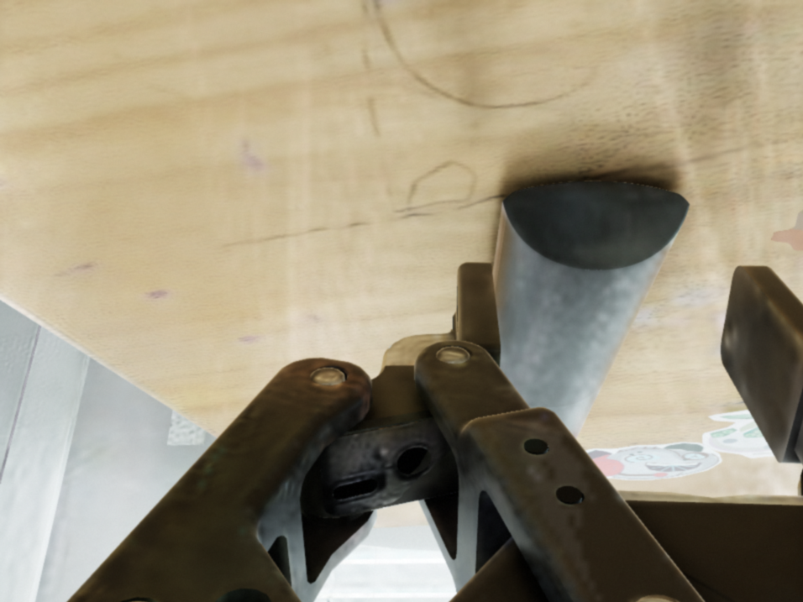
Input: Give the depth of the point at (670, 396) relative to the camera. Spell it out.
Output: two hundred seventy-one millimetres
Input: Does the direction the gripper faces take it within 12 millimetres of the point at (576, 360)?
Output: no
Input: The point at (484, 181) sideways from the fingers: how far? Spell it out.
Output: twenty-six millimetres left
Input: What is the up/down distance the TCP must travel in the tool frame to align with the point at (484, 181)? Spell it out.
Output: twenty-two millimetres up
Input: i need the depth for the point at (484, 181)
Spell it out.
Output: one hundred sixty-nine millimetres
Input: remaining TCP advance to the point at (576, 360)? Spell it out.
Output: twenty-six millimetres
